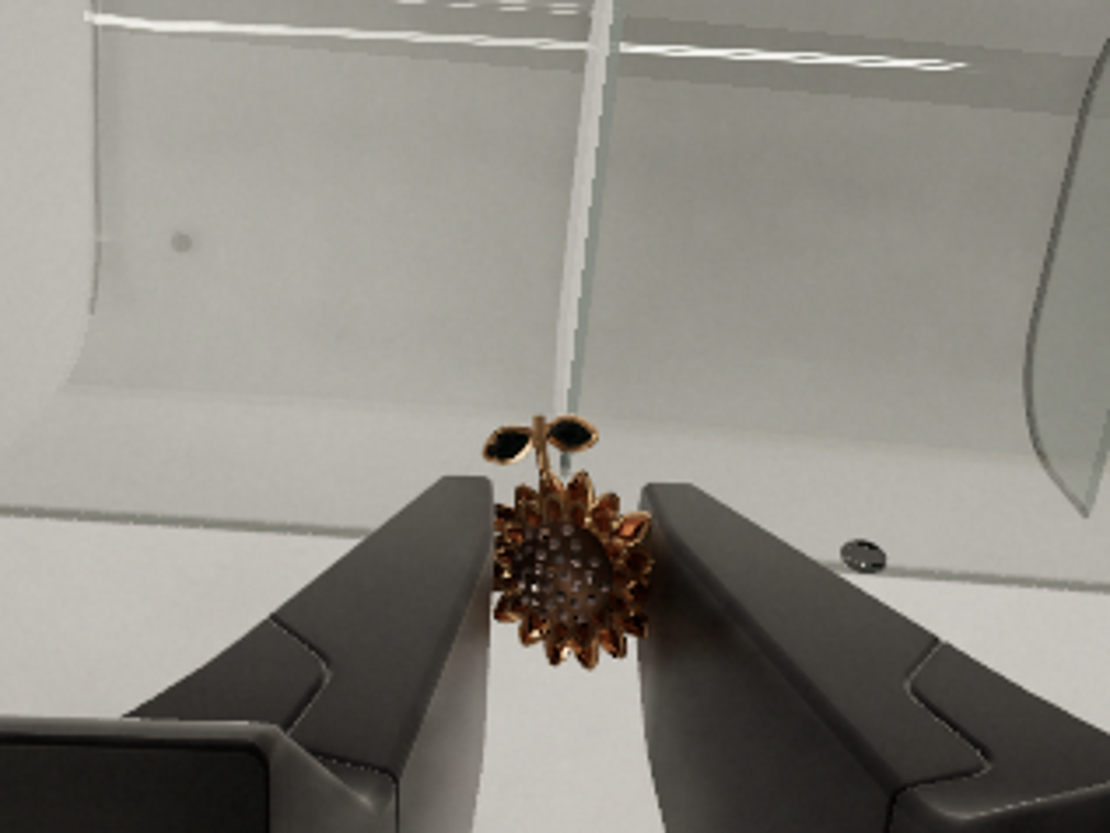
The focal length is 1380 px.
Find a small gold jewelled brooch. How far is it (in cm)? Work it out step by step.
Position in the image: (572, 572)
Endpoints: (562, 413), (578, 664)
Apparent span = √((578 - 562)² + (664 - 413)²) = 252 px
Real span ≈ 1.9 cm
Distance = focal length · real span / apparent span = 1380 · 1.9 / 252 = 10.4 cm
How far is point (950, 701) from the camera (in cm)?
6.9
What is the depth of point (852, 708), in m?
0.067
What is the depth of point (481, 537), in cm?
9.2
